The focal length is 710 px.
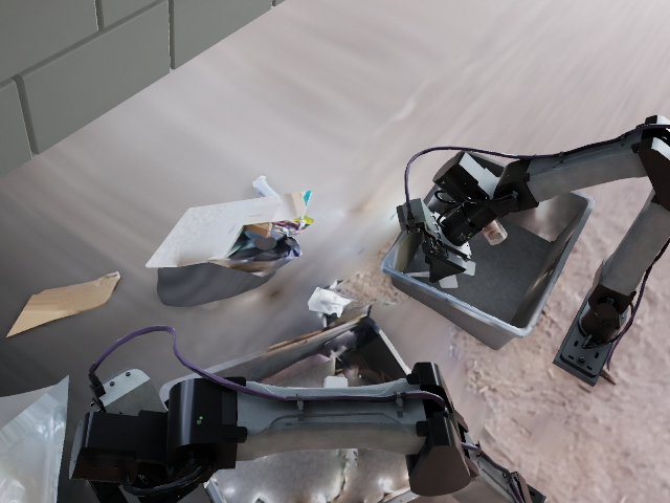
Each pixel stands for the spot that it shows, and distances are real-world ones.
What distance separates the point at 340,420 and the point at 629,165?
24.63 inches

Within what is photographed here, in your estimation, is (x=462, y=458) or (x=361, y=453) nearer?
(x=462, y=458)

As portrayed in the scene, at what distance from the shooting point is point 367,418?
66.6cm

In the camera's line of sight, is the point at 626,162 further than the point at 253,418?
Yes

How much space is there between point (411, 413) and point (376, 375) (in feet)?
1.644

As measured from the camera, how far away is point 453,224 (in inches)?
48.46

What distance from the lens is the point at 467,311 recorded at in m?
1.215

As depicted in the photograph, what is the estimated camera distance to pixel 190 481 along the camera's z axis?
2.005 ft

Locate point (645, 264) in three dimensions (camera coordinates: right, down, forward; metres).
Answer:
(0.498, 0.021, 1.132)

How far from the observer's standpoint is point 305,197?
1.146 m

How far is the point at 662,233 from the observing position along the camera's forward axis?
1080 millimetres

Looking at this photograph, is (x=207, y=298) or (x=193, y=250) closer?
(x=193, y=250)

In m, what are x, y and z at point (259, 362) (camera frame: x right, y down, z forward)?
(-0.117, 0.170, 1.087)

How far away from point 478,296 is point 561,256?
0.553 feet

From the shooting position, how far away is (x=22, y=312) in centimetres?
117.1

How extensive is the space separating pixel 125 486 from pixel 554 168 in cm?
77.5

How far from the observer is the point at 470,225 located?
47.99 inches
